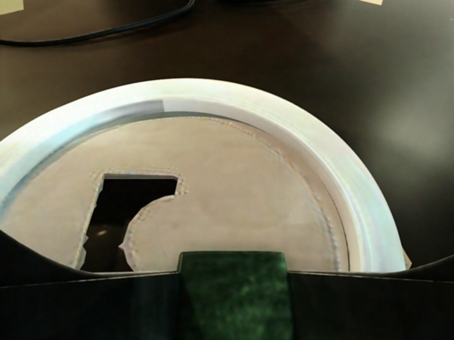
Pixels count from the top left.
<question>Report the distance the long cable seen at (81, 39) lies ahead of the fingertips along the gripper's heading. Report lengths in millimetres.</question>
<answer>184 millimetres.</answer>
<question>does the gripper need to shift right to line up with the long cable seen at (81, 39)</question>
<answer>No.</answer>
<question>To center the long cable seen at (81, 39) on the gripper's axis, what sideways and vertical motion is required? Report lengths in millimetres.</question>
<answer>102 millimetres left, 47 millimetres up.</answer>
